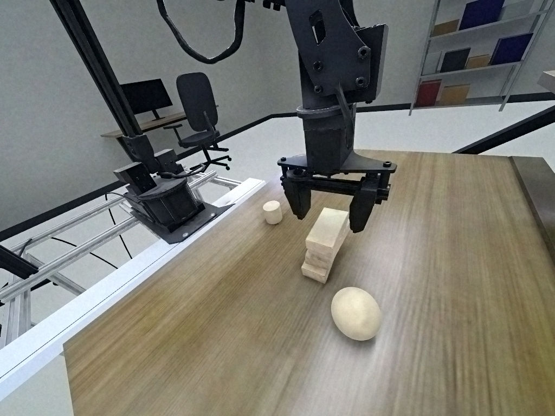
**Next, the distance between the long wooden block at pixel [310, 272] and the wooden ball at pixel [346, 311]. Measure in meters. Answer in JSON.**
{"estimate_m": 0.065}

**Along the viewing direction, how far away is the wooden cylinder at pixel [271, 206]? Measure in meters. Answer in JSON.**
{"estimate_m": 0.301}

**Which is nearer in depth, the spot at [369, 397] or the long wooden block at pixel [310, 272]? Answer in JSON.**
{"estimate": "spot at [369, 397]"}

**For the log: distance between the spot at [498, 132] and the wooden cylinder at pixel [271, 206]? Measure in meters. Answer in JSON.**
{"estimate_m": 0.456}

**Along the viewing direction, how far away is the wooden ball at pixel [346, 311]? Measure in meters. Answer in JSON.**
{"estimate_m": 0.147}

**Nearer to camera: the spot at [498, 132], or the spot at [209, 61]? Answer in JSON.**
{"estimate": "spot at [209, 61]"}

